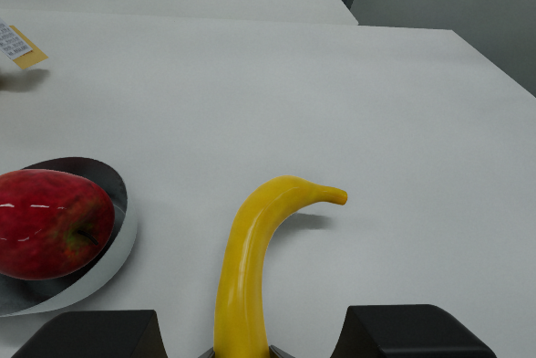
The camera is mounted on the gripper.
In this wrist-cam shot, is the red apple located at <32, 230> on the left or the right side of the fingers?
left
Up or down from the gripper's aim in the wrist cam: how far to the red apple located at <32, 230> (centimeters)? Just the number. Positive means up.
7.0
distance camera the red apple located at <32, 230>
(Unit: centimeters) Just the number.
13.0
